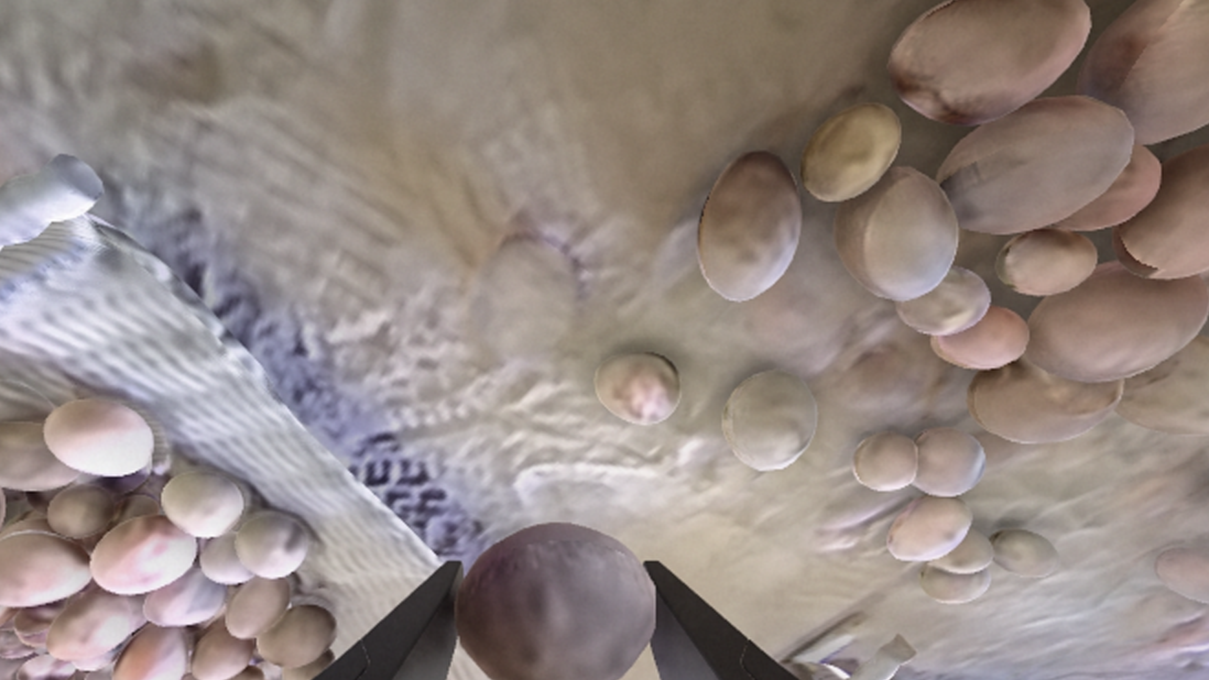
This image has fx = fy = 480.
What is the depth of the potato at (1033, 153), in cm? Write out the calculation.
Physical size: about 4.1 cm
Edge pixels: (1013, 112), (1065, 217)
Apparent size = sqrt((1065 - 1013)^2 + (217 - 112)^2) = 117 px
Distance = focal length * physical size / apparent size = 480 * 4.1 / 117 = 16.8 cm
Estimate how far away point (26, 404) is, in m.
0.255
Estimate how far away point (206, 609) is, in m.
0.297
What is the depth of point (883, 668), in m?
0.356
